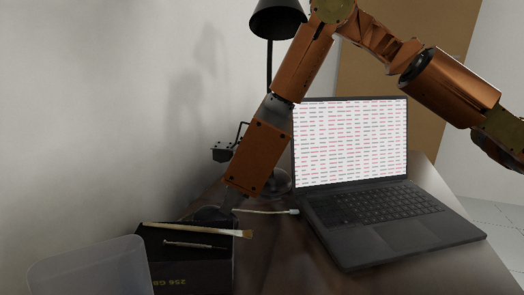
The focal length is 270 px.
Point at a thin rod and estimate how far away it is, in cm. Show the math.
Position in the image: (164, 242)
Edges: (163, 242), (226, 248)
Size in pixels = sqrt((226 - 163)**2 + (248 - 242)**2) = 63 px
Real size ~ 9.1 cm
Distance from the camera = focal length * real size / size in pixels = 270 * 9.1 / 63 = 39.0 cm
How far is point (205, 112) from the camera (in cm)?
58.9
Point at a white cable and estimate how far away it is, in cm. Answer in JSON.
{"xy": [297, 212], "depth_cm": 56.3}
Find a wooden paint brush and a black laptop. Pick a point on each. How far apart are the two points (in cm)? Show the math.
Wooden paint brush: pixel (231, 232), depth ~ 40.4 cm
Black laptop: pixel (350, 192), depth ~ 60.6 cm
Difference in the image plane ~ 24.8 cm
Depth difference = 60.6 - 40.4 = 20.2 cm
Straight-line distance = sqrt(difference in the image plane**2 + depth difference**2) = sqrt(24.8**2 + 20.2**2) = 32.0 cm
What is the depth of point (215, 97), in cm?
62.8
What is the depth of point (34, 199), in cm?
28.1
